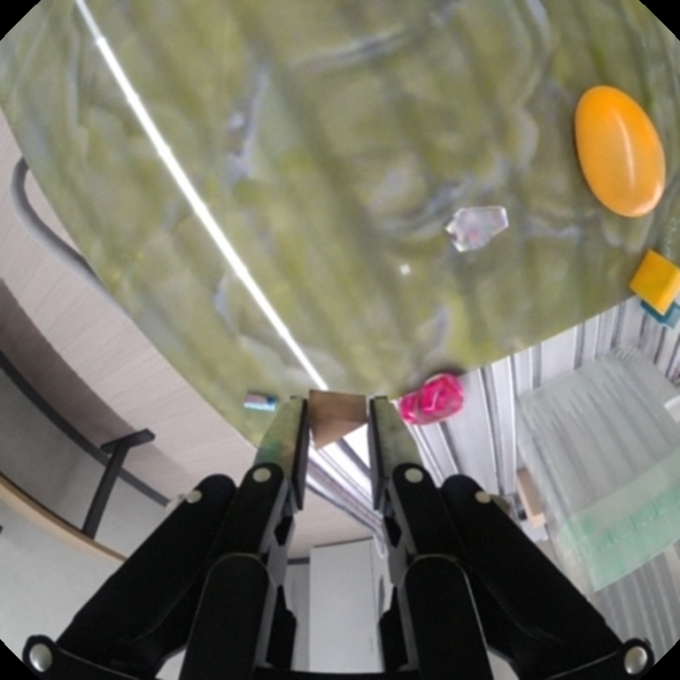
Tell me the distance from the camera to the pink rounded blob @ (421, 408). -> 18.8 centimeters
Could you check which is nearer to the camera, the small pale flat slab @ (465, 230) or the spot at (245, 85)? -> the spot at (245, 85)
How far off is the yellow toy block @ (652, 274) from whoever took this picture? -> 13.2 centimeters
closer to camera: the spot at (663, 317) or the small brown triangular block @ (331, 408)? -> the small brown triangular block @ (331, 408)
Could you estimate how far the spot at (351, 301) is from the camera? -> 16.2 centimeters
